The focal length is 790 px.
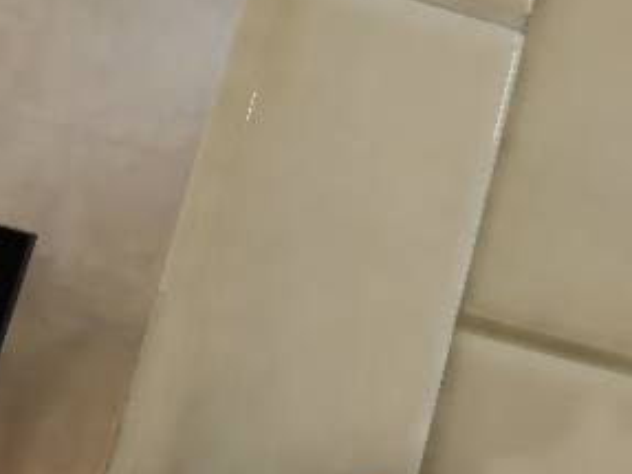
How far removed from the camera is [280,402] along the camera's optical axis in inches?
4.02

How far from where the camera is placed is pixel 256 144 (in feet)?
0.34

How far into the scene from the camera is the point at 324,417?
0.338ft

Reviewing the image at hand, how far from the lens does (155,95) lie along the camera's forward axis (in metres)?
1.03

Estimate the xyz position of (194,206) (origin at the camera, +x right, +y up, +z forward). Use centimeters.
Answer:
(-1.6, 0.4, 10.7)

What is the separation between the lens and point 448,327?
10.5 cm

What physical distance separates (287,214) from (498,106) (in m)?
0.03

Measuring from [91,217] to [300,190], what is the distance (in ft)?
3.16

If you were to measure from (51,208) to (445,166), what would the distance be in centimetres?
98.5

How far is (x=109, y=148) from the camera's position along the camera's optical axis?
1.02m

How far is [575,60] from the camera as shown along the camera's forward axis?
0.11 metres

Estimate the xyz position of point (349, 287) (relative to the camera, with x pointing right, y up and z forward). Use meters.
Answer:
(0.004, -0.006, 0.103)

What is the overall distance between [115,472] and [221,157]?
0.04 meters

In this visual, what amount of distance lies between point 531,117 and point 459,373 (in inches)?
1.42

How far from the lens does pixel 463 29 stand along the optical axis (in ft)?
0.35

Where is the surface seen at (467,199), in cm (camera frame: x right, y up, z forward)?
(2.0, 0.5, 10.5)

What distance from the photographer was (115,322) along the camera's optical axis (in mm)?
1017

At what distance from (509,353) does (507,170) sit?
24 millimetres
